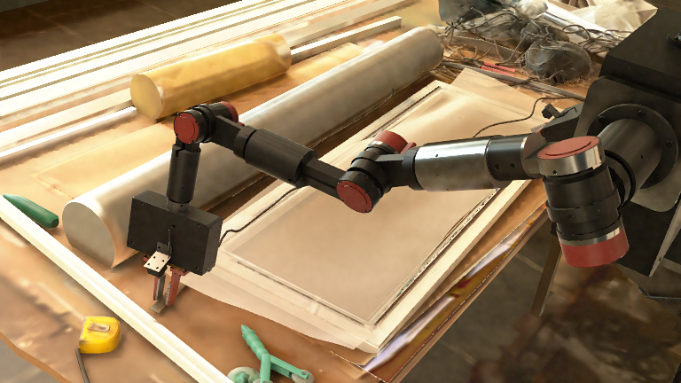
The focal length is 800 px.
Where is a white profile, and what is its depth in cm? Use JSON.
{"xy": [3, 106], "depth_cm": 176.8}
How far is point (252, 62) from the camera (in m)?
1.99
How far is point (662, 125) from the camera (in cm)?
101.5
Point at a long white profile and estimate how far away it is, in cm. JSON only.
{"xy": [77, 271], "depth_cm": 130.0}
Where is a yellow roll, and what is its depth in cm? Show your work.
Pixel: (202, 78)
Opposite edges: (204, 54), (218, 97)
Apparent size = sqrt((218 - 204)^2 + (97 - 54)^2) = 45 px
Physical size: about 10.8 cm
Distance from the camera = focal length * physical size / apparent size = 800 * 10.8 / 45 = 192.0 cm
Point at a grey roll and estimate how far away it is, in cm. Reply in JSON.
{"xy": [387, 77], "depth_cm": 198.5}
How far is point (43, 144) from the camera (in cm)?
166.2
